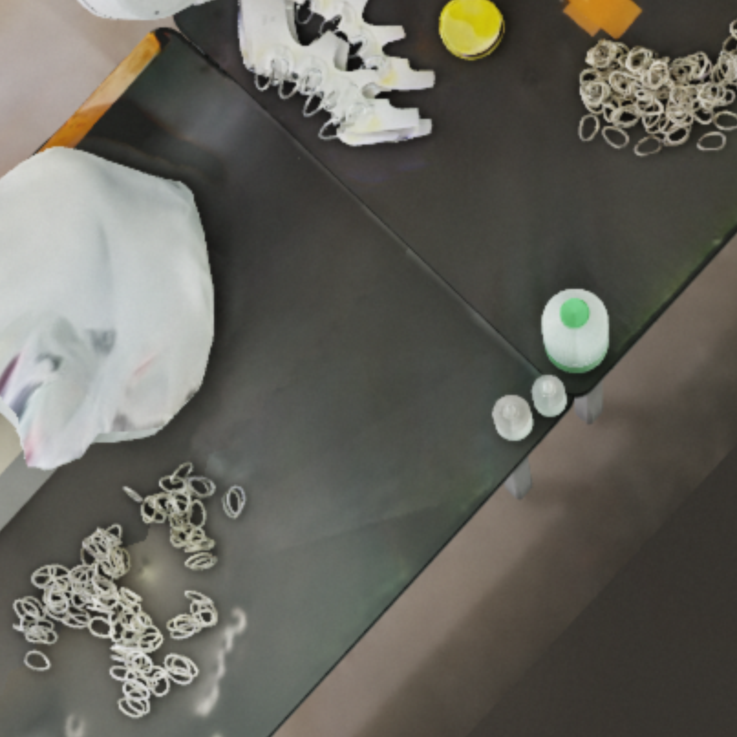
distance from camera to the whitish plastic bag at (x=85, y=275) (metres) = 4.6
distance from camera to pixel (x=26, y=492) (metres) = 4.6
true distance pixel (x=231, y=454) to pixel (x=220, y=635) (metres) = 0.2
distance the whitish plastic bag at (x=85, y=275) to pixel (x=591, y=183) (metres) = 0.5
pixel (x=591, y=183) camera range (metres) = 4.6
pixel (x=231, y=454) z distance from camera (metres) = 4.6
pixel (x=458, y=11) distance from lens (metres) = 4.7
